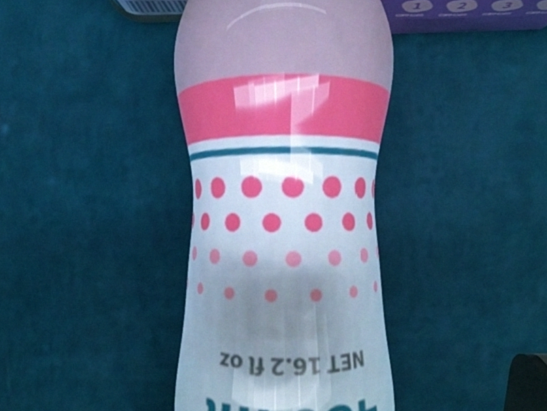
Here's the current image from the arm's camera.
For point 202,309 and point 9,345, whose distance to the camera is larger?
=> point 9,345
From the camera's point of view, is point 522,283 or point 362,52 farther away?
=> point 522,283
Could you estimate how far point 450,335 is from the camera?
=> 0.193 m
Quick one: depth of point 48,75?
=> 0.191 m
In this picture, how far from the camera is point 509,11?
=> 0.171 m
